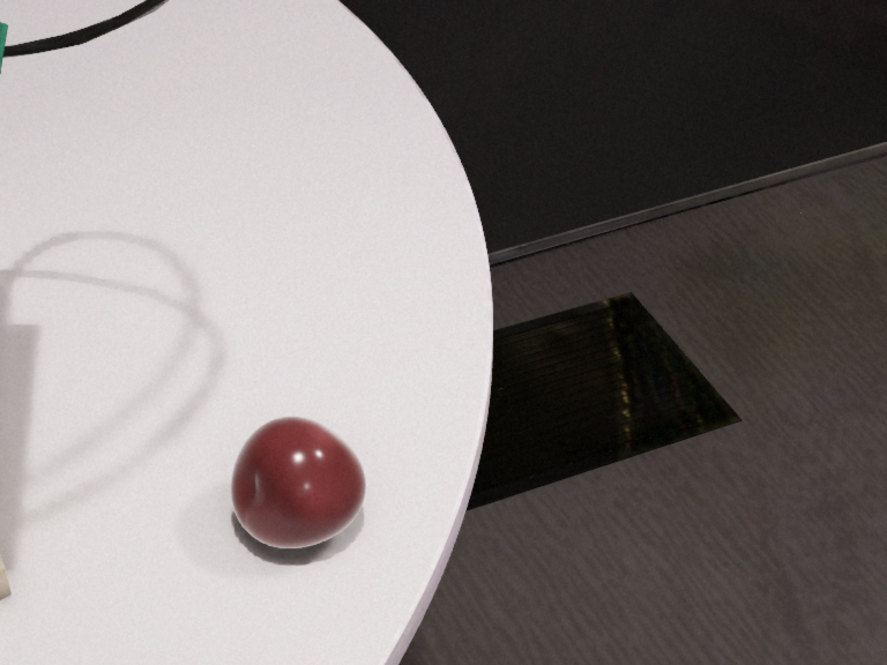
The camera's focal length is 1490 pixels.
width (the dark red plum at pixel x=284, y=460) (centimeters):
5.4
